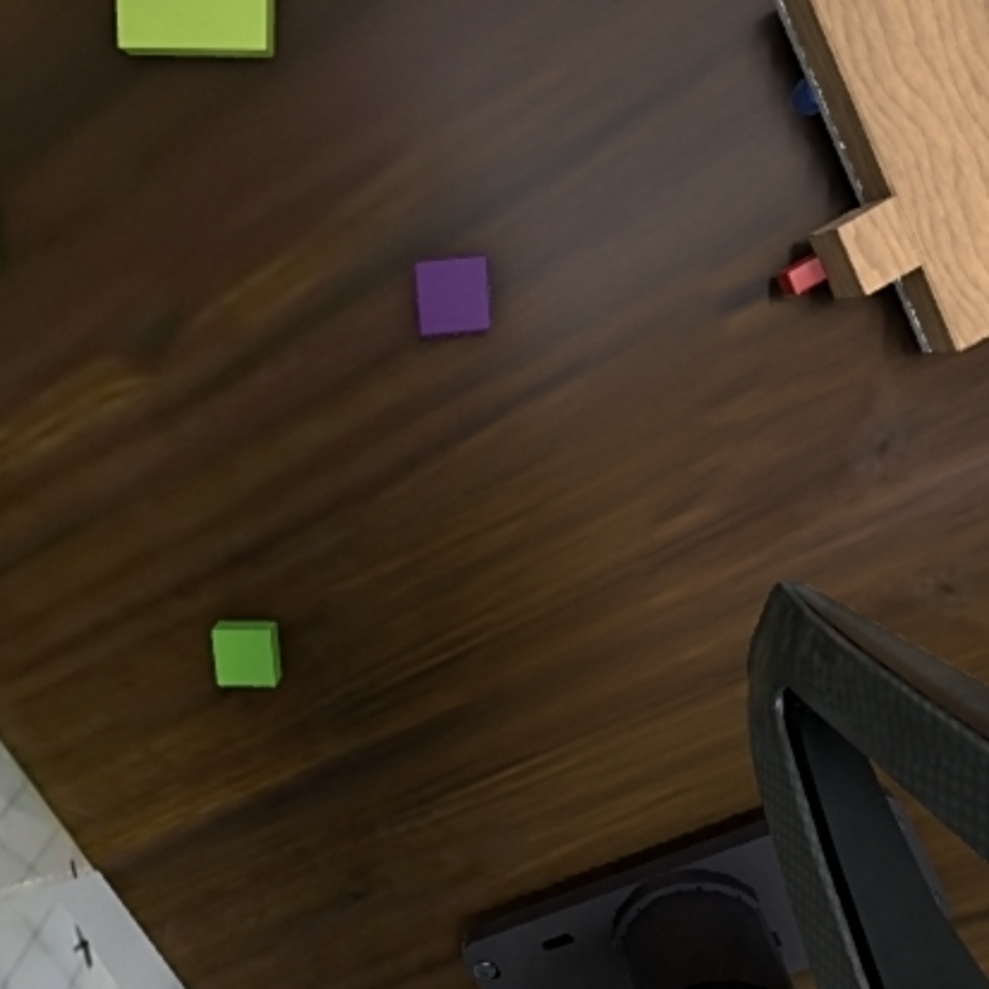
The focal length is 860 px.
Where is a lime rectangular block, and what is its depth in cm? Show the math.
Pixel: (195, 15)
Endpoints: (117, 9), (272, 9)
Size in pixels = 272 - 117 = 155 px
Actual size ≈ 5.7 cm
Distance from the camera = focal length × actual size / size in pixels = 860 × 5.7 / 155 = 31.6 cm
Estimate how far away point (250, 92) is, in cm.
32.3
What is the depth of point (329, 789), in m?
0.412
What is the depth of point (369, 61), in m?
0.314
